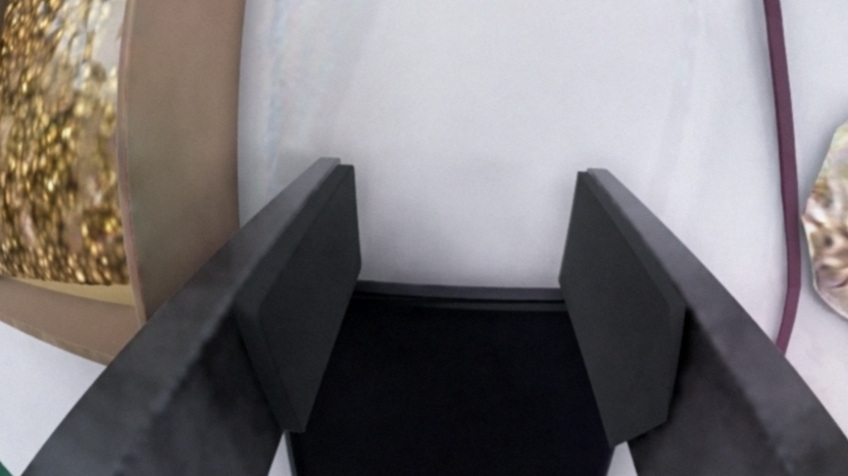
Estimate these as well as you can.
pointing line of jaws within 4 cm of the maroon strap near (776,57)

Nope

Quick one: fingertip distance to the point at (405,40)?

Approx. 0.04 m

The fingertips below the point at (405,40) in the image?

Yep

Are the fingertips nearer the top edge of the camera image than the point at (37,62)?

Nope

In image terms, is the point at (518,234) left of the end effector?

Nope

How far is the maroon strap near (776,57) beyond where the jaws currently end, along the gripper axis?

Approx. 0.02 m

